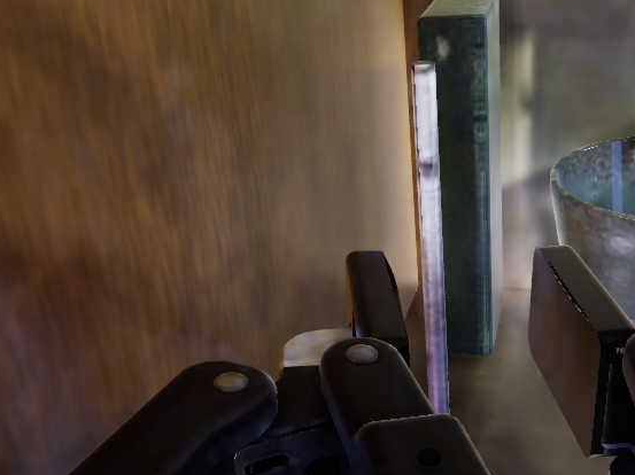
Q1. Estimate how far from the lens pixel (627,33) is.
A: 16.0 cm
B: 65.7 cm
C: 132.8 cm
D: 32.5 cm
A1. D: 32.5 cm

Q2. How far back from the lens is the thin pale upright slab located at (438,384)?
A: 23.0 cm
B: 46.6 cm
A2. A: 23.0 cm

Q3. i need the depth for pixel (565,162)
A: 4.1 cm
B: 8.0 cm
C: 30.1 cm
D: 15.5 cm
A3. C: 30.1 cm

Q4. Pixel (627,33) from the thin pale upright slab located at (438,384), distance?
A: 51.6 cm
B: 16.6 cm
C: 35.4 cm
D: 24.2 cm
A4. B: 16.6 cm

